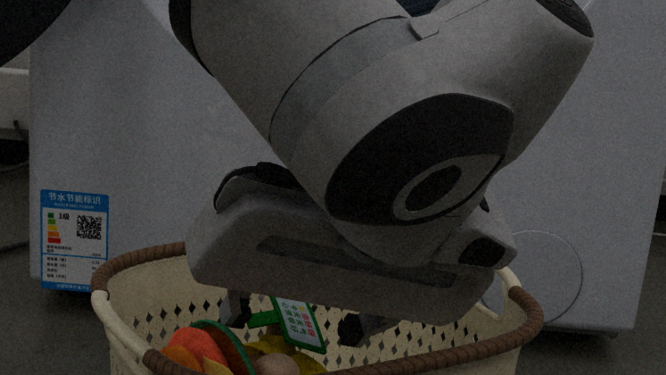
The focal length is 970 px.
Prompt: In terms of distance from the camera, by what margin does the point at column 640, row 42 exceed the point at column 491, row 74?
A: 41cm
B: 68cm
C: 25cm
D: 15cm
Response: A: 41cm

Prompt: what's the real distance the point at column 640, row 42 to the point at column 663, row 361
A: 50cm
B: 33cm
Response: B: 33cm

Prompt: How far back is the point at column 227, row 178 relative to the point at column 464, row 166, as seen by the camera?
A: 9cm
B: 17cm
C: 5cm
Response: A: 9cm

